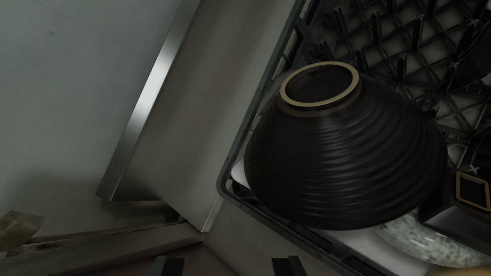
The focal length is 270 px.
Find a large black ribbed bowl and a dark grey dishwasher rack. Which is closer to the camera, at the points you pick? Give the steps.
Large black ribbed bowl: at (370, 145), depth ≈ 26.1 cm
Dark grey dishwasher rack: at (342, 255), depth ≈ 34.0 cm
Depths: 26.1 < 34.0
Closer: large black ribbed bowl
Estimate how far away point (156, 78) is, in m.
0.46
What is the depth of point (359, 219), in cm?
26.3
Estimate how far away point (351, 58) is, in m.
0.46
